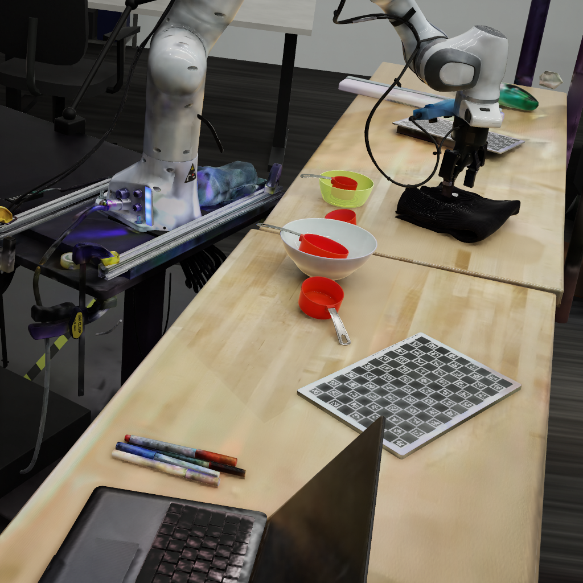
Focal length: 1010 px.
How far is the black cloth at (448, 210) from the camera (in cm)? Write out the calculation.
True size ~ 21.9 cm
Opposite edges: (399, 199), (503, 224)
Size in the image = sqrt((503 - 399)**2 + (224 - 199)**2) = 107 px
Depth = focal length * true size / size in the image = 1010 * 21.9 / 107 = 206.7 cm
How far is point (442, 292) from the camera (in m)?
1.832
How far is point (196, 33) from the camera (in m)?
1.915
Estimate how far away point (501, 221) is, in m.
2.081
